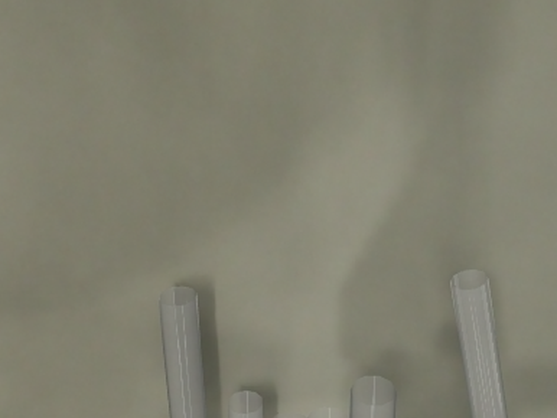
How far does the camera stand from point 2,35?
0.11 metres

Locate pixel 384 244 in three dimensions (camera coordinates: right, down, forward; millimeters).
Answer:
(16, 5, 121)

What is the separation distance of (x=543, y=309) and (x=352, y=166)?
0.04 m

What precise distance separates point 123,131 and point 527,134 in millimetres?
59

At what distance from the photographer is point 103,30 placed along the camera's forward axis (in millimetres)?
109

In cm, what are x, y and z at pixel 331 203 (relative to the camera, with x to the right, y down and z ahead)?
(0.8, -0.1, 11.9)

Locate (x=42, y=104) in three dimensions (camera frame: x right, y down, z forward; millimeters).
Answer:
(-34, -15, 115)

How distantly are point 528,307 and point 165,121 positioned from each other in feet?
0.21

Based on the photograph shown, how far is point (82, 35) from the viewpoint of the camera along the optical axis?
11.0 centimetres

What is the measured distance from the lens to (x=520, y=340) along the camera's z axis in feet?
0.42

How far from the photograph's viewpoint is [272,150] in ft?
0.38

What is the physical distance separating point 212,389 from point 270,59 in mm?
57

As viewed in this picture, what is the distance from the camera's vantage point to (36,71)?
0.11 m

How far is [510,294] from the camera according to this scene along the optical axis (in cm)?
12.4

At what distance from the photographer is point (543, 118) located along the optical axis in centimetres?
11.1

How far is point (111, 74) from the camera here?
11.2 centimetres

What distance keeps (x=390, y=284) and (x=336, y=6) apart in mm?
45

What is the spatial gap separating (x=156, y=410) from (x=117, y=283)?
2.5 centimetres
